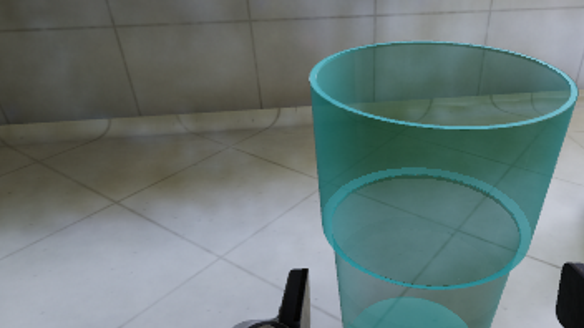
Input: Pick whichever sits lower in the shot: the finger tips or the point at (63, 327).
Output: The point at (63, 327)
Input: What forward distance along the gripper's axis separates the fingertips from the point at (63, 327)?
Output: 6.2 cm
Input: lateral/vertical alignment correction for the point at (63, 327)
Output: Left 17.5 cm, down 5.7 cm
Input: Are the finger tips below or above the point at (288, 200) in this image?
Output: Below
